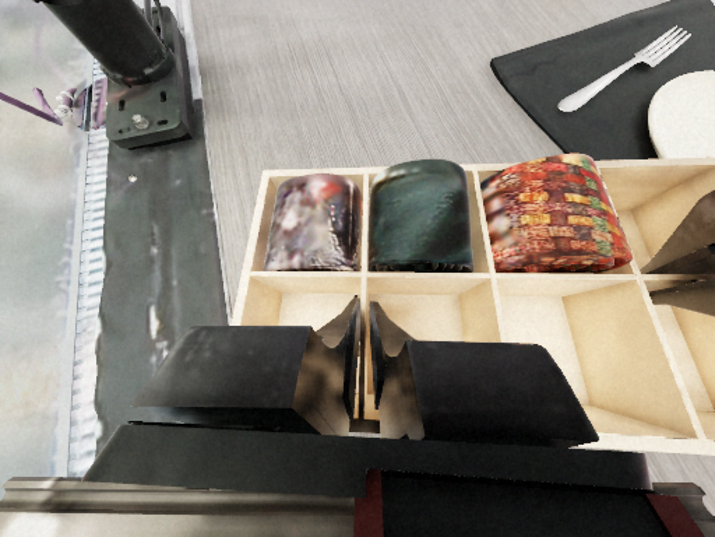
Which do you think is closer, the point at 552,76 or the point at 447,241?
the point at 447,241

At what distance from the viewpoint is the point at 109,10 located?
184 mm

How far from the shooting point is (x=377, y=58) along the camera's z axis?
0.279 m

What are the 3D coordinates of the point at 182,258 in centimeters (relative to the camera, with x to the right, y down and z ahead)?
(-16.0, -1.0, 19.8)

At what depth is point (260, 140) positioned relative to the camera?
0.241 metres

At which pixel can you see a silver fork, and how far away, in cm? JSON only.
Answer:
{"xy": [587, 94], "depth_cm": 25.2}

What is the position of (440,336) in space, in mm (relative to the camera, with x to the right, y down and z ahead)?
(63, 51, 164)

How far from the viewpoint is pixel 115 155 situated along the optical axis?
227 mm

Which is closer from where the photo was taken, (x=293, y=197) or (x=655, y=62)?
(x=293, y=197)

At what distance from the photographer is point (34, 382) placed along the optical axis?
17.0 cm

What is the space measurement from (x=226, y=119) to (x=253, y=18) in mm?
183

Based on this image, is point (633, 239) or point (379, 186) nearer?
point (379, 186)

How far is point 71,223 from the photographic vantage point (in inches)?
8.23

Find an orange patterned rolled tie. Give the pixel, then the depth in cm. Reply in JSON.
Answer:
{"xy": [578, 230], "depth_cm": 11.2}

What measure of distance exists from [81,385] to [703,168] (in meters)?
0.470

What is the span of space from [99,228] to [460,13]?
0.518 m

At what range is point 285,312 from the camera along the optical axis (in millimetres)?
178

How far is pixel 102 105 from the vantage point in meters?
0.253

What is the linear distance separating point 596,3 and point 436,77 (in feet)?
0.958
